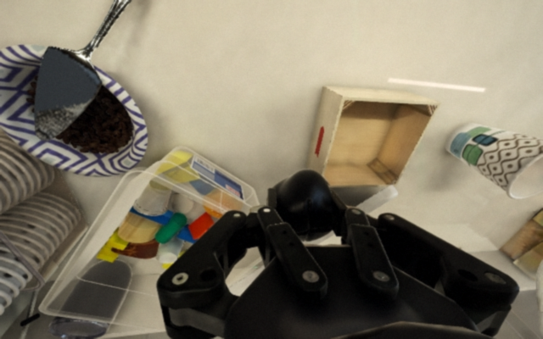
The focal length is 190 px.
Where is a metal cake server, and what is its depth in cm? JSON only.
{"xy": [71, 79], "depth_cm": 19.4}
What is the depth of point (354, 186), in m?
0.29
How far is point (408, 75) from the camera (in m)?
0.28
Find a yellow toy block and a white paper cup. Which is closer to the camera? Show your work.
Yellow toy block: at (114, 242), depth ≈ 34.0 cm
White paper cup: at (492, 159), depth ≈ 27.9 cm
Comparison: 27.9 < 34.0
Answer: white paper cup
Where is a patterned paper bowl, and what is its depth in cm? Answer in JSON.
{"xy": [18, 123], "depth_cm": 21.9}
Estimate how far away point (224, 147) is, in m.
0.30
